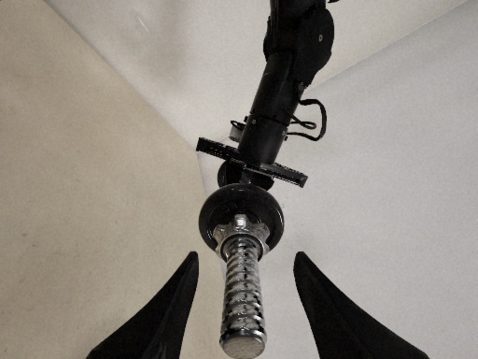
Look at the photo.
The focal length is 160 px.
The forward offset of the silver star nut located at <244, 227> from the gripper's fingertips along the gripper's axis is 2.0 centimetres.
Centering the tool tip on the surface at <19, 194> calls for a sideways translation of 30.9 centimetres to the left.
The lateral shift required before the jaws line up with the surface at <44, 340> is 23.0 centimetres to the left.
Pointing the fingers straight at the silver star nut located at <244, 227> calls for a shift of 0.1 centimetres to the left and 1.8 centimetres up.
In the end effector's own frame, reaching the surface at <55, 294> takes a move of 24.5 centimetres to the left, 10.8 centimetres down and 5.1 centimetres forward.
